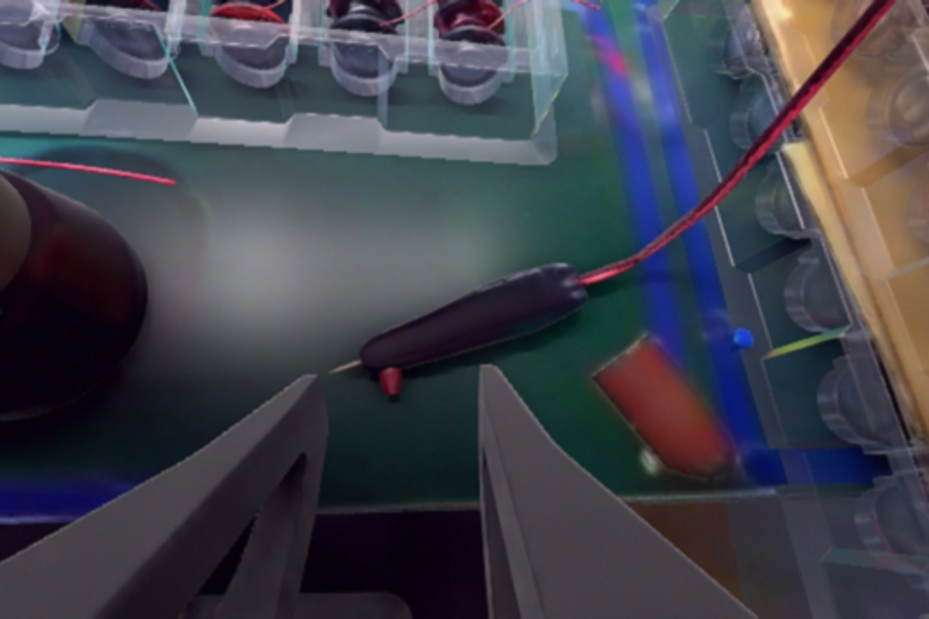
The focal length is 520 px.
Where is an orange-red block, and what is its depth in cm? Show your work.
Position in the image: (673, 406)
Opposite edges: (620, 354), (720, 474)
Size in the image = √((720 - 620)² + (474 - 354)²) = 156 px
Real size ≈ 7.2 cm
Depth = focal length · real size / size in the image = 520 · 7.2 / 156 = 24.0 cm
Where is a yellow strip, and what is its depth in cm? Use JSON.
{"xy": [809, 188], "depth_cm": 25.2}
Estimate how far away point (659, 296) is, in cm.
27.4
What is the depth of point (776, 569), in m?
0.975
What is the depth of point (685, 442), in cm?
24.7
